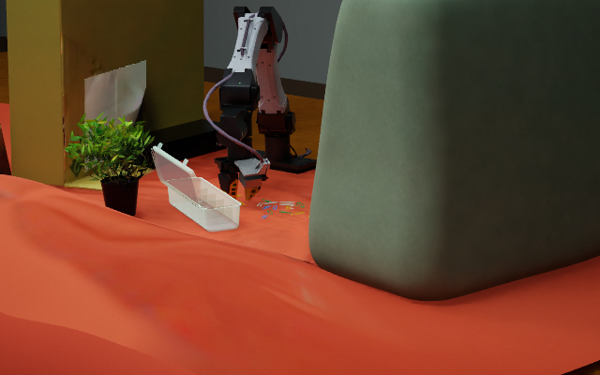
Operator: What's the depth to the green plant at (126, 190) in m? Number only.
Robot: 4.03
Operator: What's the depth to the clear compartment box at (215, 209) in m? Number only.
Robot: 3.90
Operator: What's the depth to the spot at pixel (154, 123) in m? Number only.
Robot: 4.72
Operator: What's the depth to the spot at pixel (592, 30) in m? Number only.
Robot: 3.50
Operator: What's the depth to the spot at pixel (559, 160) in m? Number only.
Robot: 3.51
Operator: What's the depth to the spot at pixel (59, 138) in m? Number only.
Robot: 4.31
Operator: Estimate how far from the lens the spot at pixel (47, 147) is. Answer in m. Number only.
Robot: 4.33
